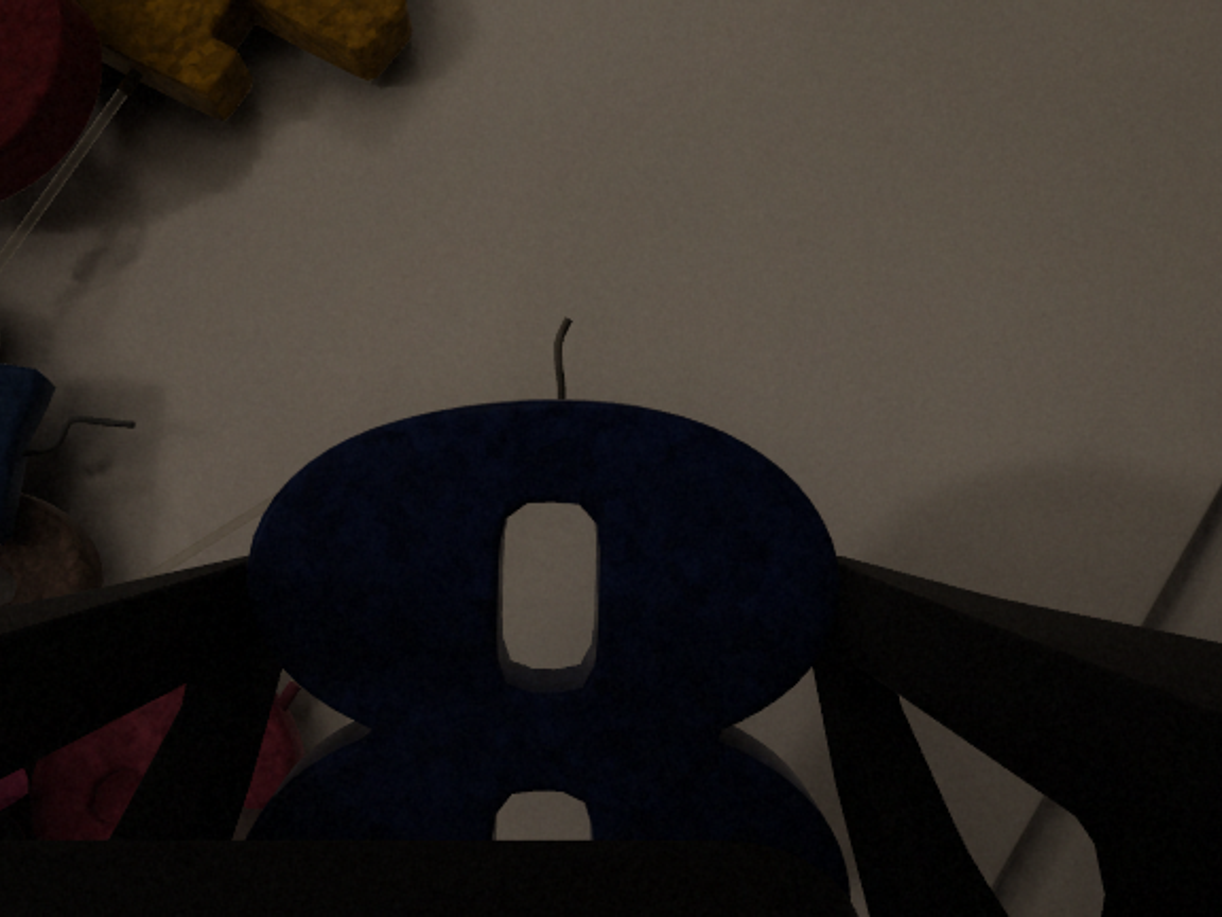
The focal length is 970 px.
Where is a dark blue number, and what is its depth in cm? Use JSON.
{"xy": [353, 561], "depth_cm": 10.2}
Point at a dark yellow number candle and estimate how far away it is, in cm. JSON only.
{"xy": [172, 54], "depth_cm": 19.1}
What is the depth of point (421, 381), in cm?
19.3
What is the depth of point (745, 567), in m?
0.104
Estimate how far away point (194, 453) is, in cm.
19.0
